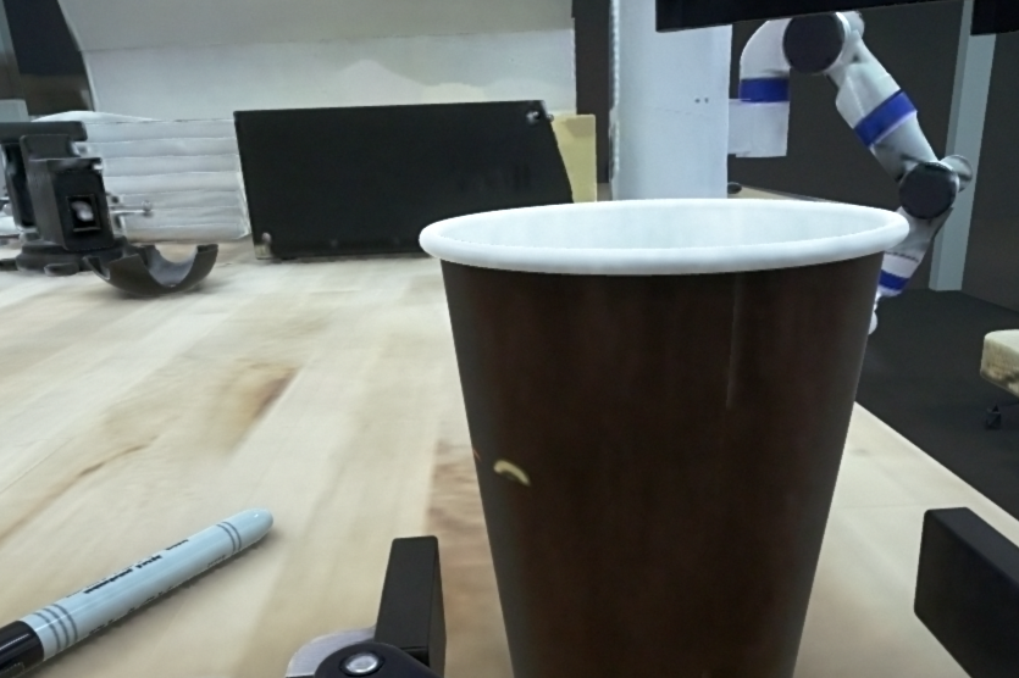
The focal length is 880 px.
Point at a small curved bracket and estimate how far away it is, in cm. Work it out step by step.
Location: (132, 267)
Opposite edges: (92, 271), (212, 268)
Size in pixels = √((212 − 92)² + (271 − 268)²) = 120 px
True size ≈ 10.0 cm
Distance from the camera = focal length × true size / size in pixels = 880 × 10.0 / 120 = 73.3 cm
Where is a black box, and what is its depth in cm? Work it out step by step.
Location: (375, 188)
Opposite edges: (244, 186), (564, 167)
Size in pixels = √((564 − 244)² + (186 − 167)²) = 321 px
True size ≈ 32.7 cm
Distance from the camera = focal length × true size / size in pixels = 880 × 32.7 / 321 = 89.6 cm
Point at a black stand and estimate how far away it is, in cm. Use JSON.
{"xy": [44, 170], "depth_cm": 86.9}
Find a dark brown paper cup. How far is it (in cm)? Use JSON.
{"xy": [740, 363], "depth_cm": 13.6}
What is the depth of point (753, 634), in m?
0.16
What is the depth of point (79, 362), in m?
0.53
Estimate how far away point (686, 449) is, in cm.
14.2
